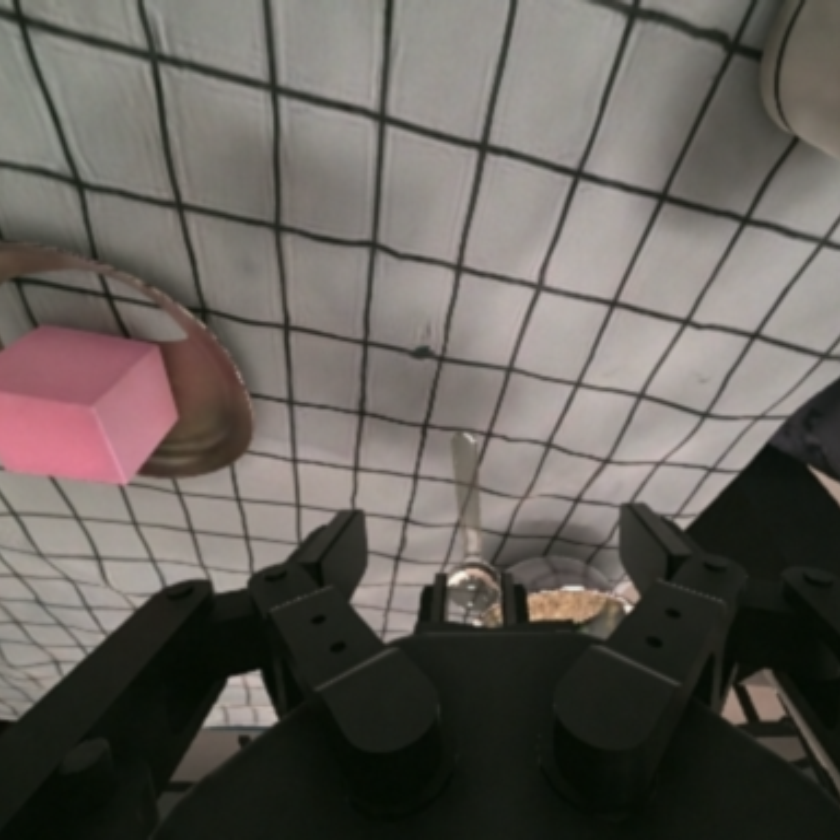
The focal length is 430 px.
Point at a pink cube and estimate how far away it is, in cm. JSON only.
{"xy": [97, 407], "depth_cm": 17.7}
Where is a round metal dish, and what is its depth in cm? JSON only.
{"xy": [204, 370], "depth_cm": 22.3}
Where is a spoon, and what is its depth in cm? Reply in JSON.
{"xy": [480, 580], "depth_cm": 24.0}
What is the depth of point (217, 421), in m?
0.25
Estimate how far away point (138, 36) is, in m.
0.14
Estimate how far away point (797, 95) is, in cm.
13.2
